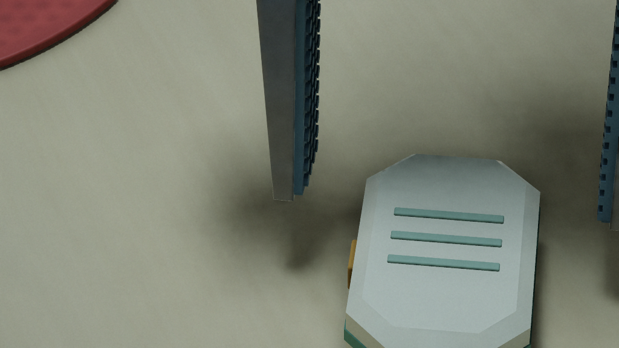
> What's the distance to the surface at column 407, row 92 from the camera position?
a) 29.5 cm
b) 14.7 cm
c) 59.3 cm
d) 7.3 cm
c
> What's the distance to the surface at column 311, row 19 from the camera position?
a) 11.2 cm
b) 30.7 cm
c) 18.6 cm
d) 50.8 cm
d
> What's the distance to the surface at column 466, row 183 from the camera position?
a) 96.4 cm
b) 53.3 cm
b
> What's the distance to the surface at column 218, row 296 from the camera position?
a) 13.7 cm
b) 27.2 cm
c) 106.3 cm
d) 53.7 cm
d
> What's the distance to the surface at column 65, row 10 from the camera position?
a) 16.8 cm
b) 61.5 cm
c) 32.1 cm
b
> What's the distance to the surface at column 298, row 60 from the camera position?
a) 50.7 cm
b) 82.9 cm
a
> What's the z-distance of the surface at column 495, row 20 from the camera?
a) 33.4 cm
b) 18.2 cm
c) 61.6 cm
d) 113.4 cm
c
